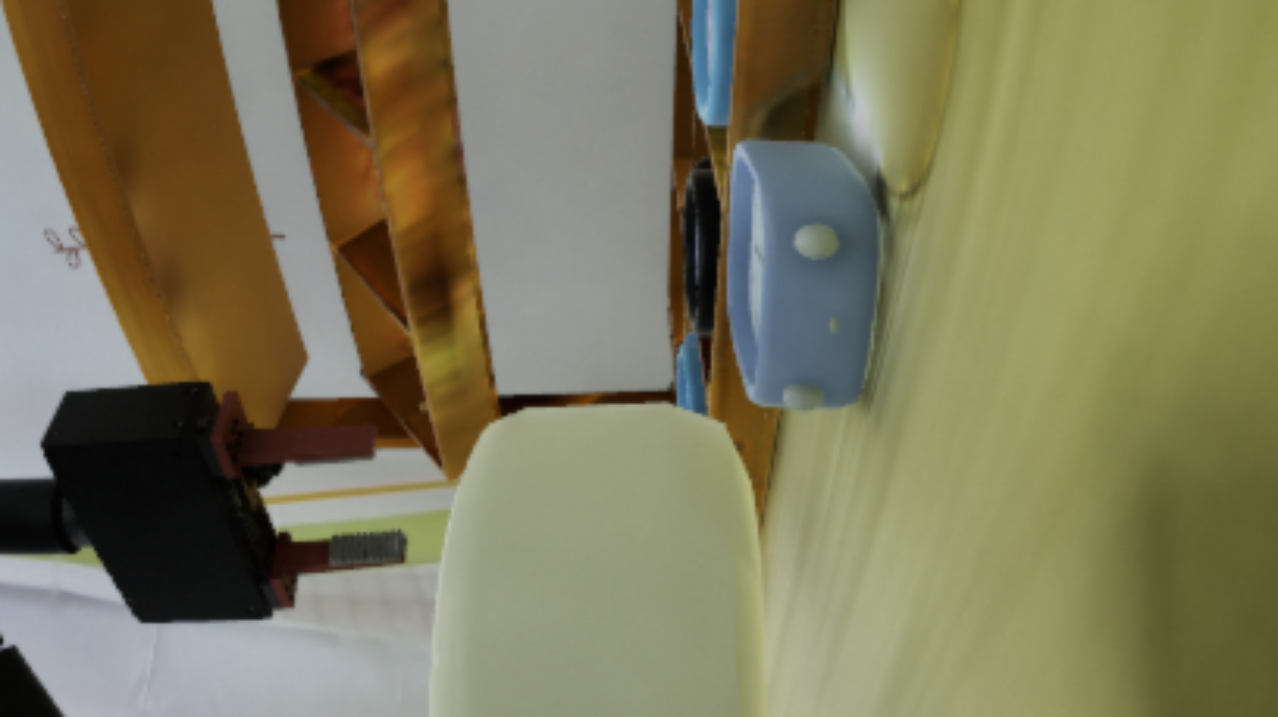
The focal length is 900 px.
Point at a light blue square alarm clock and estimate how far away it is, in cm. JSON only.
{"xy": [800, 245], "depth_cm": 28.4}
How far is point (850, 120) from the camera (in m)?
0.326
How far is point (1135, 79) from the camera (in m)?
0.141
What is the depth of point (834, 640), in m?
0.364
